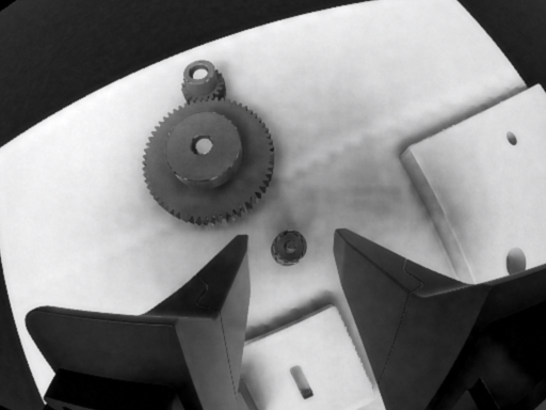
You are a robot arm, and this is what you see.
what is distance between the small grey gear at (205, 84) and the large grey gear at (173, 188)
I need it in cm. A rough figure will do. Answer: 5
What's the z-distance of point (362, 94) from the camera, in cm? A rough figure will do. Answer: 16
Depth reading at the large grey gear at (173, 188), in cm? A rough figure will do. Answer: 13
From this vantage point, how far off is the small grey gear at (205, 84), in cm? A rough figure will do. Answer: 13
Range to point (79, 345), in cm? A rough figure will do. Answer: 4
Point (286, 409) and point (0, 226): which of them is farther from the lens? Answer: point (0, 226)
